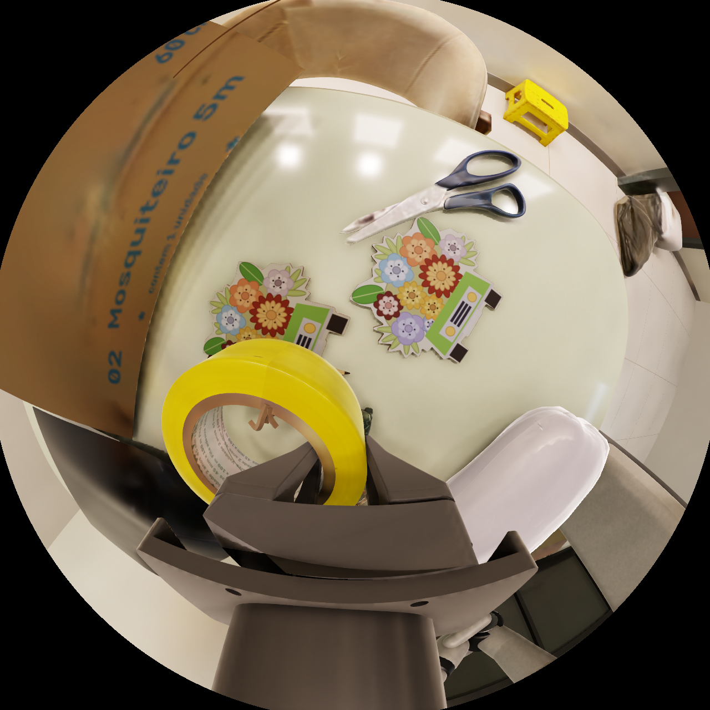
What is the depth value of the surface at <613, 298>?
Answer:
18.7 cm
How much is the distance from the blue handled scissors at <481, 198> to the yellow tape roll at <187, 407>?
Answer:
24.3 cm
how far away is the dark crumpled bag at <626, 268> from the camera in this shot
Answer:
81.5 cm
